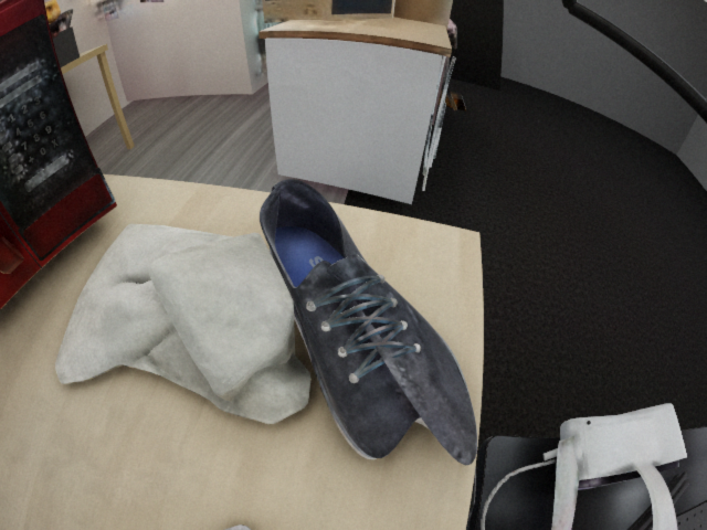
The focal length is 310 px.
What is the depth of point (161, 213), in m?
0.306
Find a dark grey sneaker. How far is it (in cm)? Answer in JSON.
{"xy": [417, 372], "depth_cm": 16.3}
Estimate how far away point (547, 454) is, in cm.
23.0
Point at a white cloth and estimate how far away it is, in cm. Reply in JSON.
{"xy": [196, 279], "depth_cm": 15.0}
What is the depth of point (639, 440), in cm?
18.6
